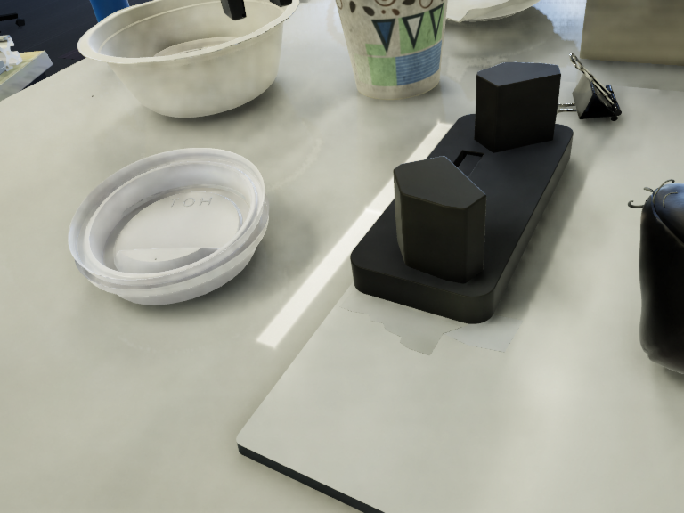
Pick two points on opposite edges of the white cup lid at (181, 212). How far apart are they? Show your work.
Physical size: about 9.4 cm
Edge pixels: (69, 250), (264, 185)
Size in the image = sqrt((264 - 69)^2 + (250 - 185)^2) = 206 px
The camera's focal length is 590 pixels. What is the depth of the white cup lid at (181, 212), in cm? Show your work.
Distance from the camera = focal length * physical size / size in the image = 590 * 9.4 / 206 = 26.9 cm
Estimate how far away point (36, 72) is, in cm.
82.8
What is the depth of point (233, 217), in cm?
28.8
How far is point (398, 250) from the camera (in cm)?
23.9
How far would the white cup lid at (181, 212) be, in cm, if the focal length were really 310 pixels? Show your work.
Distance from the camera = focal length * physical size / size in the image = 310 * 9.4 / 206 = 14.1 cm
